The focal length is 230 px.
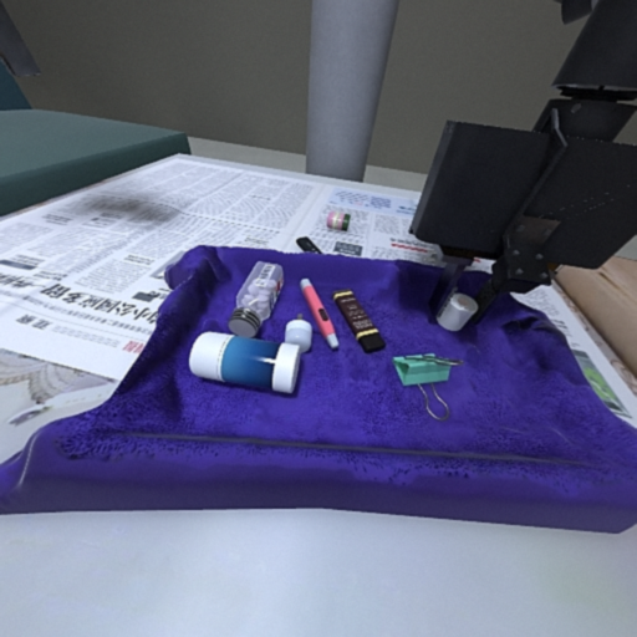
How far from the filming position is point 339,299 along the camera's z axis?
0.25 metres

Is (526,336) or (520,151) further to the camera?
(526,336)

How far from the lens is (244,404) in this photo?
17.5cm

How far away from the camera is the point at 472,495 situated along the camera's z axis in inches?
5.04

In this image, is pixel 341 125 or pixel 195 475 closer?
pixel 195 475

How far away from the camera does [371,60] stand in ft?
1.58

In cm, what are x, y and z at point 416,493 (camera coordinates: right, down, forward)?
(5.4, 9.7, 12.8)

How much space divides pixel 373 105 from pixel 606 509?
0.74 m

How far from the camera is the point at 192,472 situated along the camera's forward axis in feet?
0.40

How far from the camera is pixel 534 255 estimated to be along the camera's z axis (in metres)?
0.16

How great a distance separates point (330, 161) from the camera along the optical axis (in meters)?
0.61

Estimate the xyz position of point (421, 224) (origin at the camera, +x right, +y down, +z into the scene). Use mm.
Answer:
(81, -74, 181)

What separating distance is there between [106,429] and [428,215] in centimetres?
25.0

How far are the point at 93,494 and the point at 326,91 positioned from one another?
2.412 feet

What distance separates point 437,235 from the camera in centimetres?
17.9

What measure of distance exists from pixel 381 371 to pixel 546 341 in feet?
0.48

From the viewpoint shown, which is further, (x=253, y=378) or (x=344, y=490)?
(x=253, y=378)
